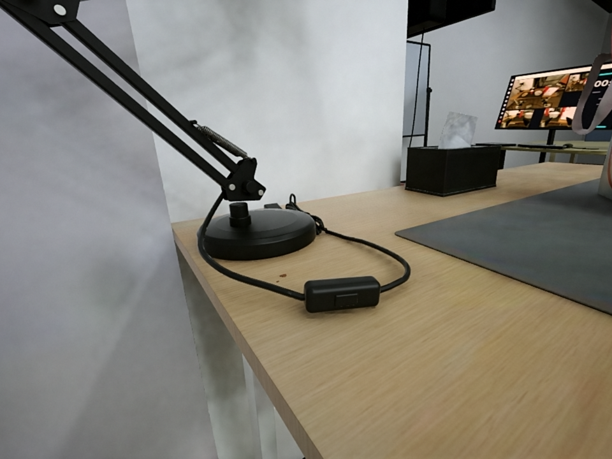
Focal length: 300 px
Less than 900 mm from the camera: is that where the surface at x=5, y=370 is? Yes or no?
Yes.

At what distance from the camera does the black tissue box at x=436, y=163 appear?
580 mm.

Could you work out the distance between the black tissue box at x=436, y=163 and the surface at x=398, y=48?
Looks like 276 mm.

What's the depth to the grey desk mat at x=531, y=243?
Roughly 319 mm.

Is the tissue sheet at x=457, y=130 at a shallower depth than the black desk lamp at x=39, y=20? Yes or no?
No.

Find the distance between the surface at x=398, y=48 and the camera.
Looks like 634 mm.

